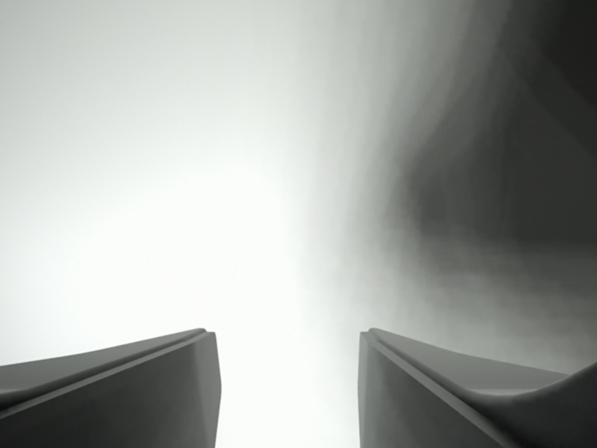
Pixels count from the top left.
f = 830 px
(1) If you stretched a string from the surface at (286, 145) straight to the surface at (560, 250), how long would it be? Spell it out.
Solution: seven centimetres
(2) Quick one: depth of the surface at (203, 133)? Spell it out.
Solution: nineteen centimetres
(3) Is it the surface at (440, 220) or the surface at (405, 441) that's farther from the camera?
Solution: the surface at (440, 220)
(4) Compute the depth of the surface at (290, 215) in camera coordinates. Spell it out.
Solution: nineteen centimetres
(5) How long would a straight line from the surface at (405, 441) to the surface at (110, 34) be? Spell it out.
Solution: fifteen centimetres
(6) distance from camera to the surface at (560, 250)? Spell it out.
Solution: eighteen centimetres
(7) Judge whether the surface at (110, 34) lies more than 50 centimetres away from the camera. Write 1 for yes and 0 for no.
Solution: 0
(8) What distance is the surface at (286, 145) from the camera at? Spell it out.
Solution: nineteen centimetres
